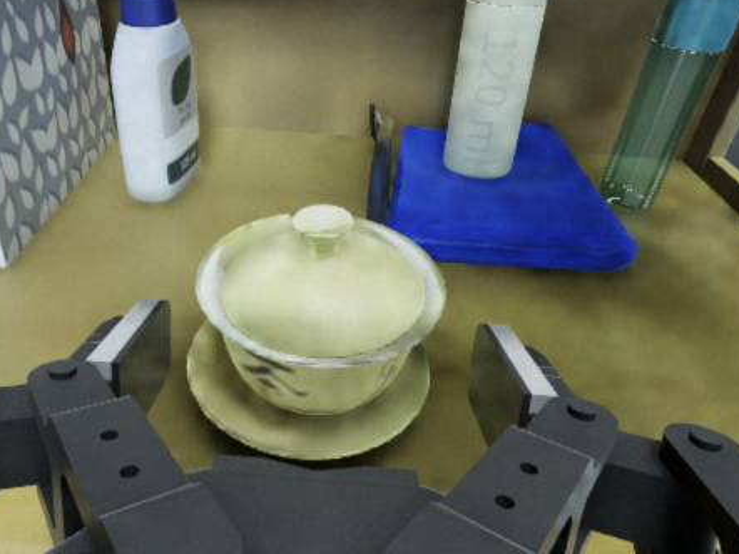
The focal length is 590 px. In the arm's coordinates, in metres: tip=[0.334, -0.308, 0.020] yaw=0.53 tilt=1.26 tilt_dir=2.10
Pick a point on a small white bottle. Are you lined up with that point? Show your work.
Small white bottle: at (169, 114)
Where the gripper would land, going straight down: (306, 513)
Offset right in the image: about -0.094 m
Offset up in the image: about 0.205 m
Image right, in the arm's axes = (cos(yaw), sin(yaw)) = (cos(0.53), sin(0.53)) = (0.863, 0.506)
Image up, in the arm's axes = (-sin(yaw), cos(yaw)) = (-0.506, 0.863)
Move = offset right * image right + offset up * image up = -0.094 * (0.863, 0.506) + 0.205 * (-0.506, 0.863) = (-0.185, 0.129) m
New position = tip + move = (0.334, -0.308) + (-0.185, 0.129) = (0.149, -0.179) m
Distance to move = sqrt((-0.185)^2 + 0.129^2) = 0.226 m
Lined up (within 0.02 m)? 0.226 >= 0.02, so no
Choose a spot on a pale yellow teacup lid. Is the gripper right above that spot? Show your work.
Pale yellow teacup lid: at (291, 277)
Where the gripper would land, going straight down: (306, 513)
Offset right in the image: about -0.011 m
Offset up in the image: about 0.043 m
Image right, in the arm's axes = (cos(yaw), sin(yaw)) = (cos(0.53), sin(0.53)) = (0.863, 0.506)
Image up, in the arm's axes = (-sin(yaw), cos(yaw)) = (-0.506, 0.863)
Move = offset right * image right + offset up * image up = -0.011 * (0.863, 0.506) + 0.043 * (-0.506, 0.863) = (-0.031, 0.032) m
New position = tip + move = (0.334, -0.308) + (-0.031, 0.032) = (0.303, -0.276) m
Distance to move = sqrt((-0.031)^2 + 0.032^2) = 0.045 m
Lined up (within 0.02 m)? 0.045 >= 0.02, so no
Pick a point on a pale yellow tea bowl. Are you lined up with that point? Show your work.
Pale yellow tea bowl: at (315, 394)
Where the gripper would land, going straight down: (306, 513)
Offset right in the image: about 0.000 m
Offset up in the image: about 0.020 m
Image right, in the arm's axes = (cos(yaw), sin(yaw)) = (cos(0.53), sin(0.53)) = (0.863, 0.506)
Image up, in the arm's axes = (-sin(yaw), cos(yaw)) = (-0.506, 0.863)
Move = offset right * image right + offset up * image up = 0.000 * (0.863, 0.506) + 0.020 * (-0.506, 0.863) = (-0.010, 0.017) m
New position = tip + move = (0.334, -0.308) + (-0.010, 0.017) = (0.324, -0.291) m
Distance to move = sqrt((-0.010)^2 + 0.017^2) = 0.01972 m
Lined up (within 0.02 m)? 0.01972 < 0.02, so yes
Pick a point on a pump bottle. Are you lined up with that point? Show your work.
Pump bottle: at (489, 116)
Where the gripper would land, going straight down: (306, 513)
Offset right in the image: about 0.097 m
Offset up in the image: about 0.243 m
Image right, in the arm's axes = (cos(yaw), sin(yaw)) = (cos(0.53), sin(0.53)) = (0.863, 0.506)
Image up, in the arm's axes = (-sin(yaw), cos(yaw)) = (-0.506, 0.863)
Move = offset right * image right + offset up * image up = 0.097 * (0.863, 0.506) + 0.243 * (-0.506, 0.863) = (-0.039, 0.259) m
New position = tip + move = (0.334, -0.308) + (-0.039, 0.259) = (0.295, -0.049) m
Distance to move = sqrt((-0.039)^2 + 0.259^2) = 0.262 m
Lined up (within 0.02 m)? 0.262 >= 0.02, so no
